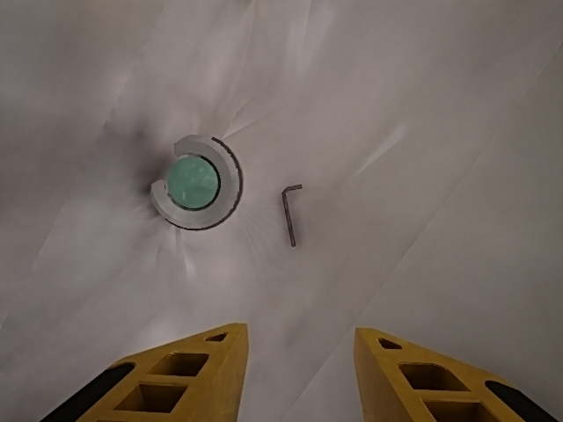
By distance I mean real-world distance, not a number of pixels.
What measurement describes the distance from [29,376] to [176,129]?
19.7cm

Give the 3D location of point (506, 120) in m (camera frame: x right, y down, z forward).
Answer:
(0.118, -0.048, 0.143)

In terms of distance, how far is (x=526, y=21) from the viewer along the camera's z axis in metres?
0.140

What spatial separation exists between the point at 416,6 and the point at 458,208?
11.2 cm

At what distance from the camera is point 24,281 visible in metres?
0.169

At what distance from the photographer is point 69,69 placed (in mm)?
127

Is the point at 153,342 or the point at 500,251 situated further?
the point at 153,342

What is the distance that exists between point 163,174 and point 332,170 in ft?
0.352

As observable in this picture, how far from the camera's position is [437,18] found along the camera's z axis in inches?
5.83

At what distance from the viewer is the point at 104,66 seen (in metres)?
0.137

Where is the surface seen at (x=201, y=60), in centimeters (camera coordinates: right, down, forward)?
(-4.6, -8.7, 15.7)

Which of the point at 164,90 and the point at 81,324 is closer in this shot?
the point at 164,90

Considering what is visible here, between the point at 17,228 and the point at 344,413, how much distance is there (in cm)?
20.1

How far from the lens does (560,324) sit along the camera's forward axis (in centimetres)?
8.8

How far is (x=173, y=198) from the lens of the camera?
175mm

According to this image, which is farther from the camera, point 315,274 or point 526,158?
point 315,274

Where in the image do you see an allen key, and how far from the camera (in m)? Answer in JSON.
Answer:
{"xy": [290, 225], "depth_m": 0.175}

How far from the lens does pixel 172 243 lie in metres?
0.186
